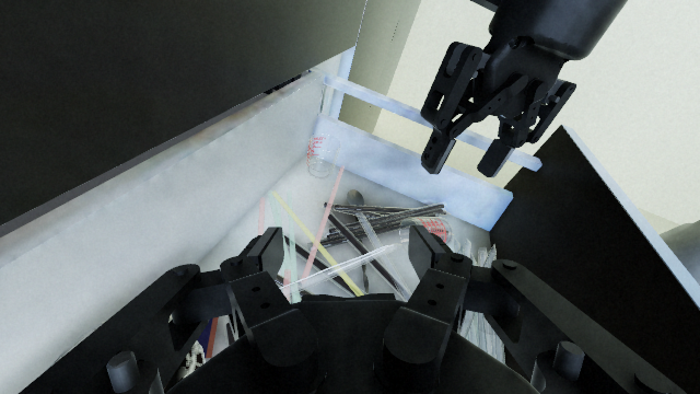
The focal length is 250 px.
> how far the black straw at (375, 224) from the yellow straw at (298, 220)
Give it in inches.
3.8
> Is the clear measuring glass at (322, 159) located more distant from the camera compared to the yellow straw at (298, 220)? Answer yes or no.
yes
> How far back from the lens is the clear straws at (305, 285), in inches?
8.4
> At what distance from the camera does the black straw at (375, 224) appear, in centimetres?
31.6
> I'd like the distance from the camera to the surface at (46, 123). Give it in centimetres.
8.1
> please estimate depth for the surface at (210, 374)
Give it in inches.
2.2
